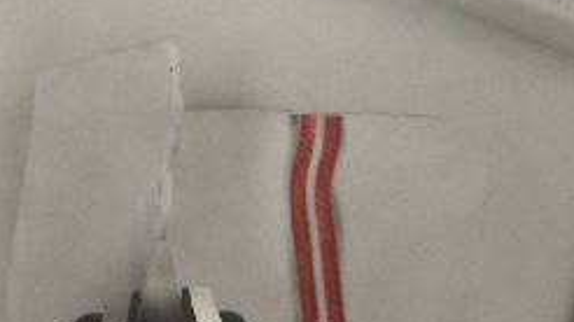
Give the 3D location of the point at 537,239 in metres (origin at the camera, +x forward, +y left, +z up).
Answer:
(0.341, -0.103, -0.032)

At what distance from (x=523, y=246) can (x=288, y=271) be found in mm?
99

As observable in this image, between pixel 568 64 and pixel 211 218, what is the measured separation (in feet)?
0.56

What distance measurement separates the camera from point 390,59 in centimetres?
34.3

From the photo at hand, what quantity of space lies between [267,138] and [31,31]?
0.367ft

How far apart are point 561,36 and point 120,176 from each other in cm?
22.0

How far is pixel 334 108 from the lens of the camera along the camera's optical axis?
33.6 cm

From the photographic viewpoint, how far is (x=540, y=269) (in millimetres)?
339

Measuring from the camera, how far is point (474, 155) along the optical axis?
34.2cm

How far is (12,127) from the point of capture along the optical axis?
311 millimetres

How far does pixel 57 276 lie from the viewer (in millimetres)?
209

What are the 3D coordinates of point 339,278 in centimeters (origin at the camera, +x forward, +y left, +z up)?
(32.4, -2.1, -4.8)

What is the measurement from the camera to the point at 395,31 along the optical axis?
346 millimetres

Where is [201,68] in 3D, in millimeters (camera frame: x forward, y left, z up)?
(329, 37, 40)

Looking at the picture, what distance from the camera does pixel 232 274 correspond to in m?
0.31

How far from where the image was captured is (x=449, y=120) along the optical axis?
34.3cm
